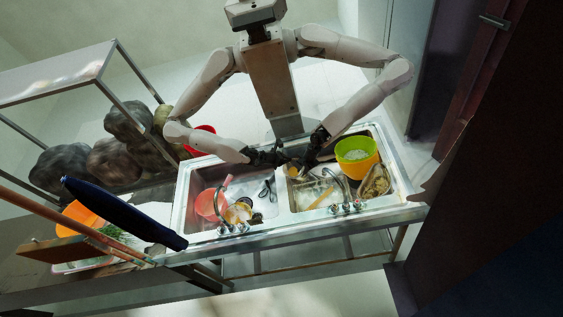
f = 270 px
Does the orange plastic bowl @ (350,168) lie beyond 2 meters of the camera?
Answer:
No
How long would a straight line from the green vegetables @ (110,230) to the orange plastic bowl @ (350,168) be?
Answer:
distance from the green vegetables @ (110,230) to the orange plastic bowl @ (350,168) is roughly 1.2 meters
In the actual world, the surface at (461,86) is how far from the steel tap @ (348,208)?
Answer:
The surface at (461,86) and the steel tap @ (348,208) are 1.0 meters apart.
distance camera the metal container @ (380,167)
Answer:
The metal container @ (380,167) sits 1.3 meters from the camera.
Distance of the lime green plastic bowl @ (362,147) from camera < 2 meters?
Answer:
Yes
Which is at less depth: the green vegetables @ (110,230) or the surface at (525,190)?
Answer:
Of the green vegetables @ (110,230) and the surface at (525,190), the camera is closer to the surface at (525,190).
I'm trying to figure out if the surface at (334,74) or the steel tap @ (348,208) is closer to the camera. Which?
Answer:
The surface at (334,74) and the steel tap @ (348,208) differ in depth, and the closer of them is the steel tap @ (348,208).
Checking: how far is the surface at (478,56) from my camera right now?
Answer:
From where the picture was taken, the surface at (478,56) is about 1.4 meters away.
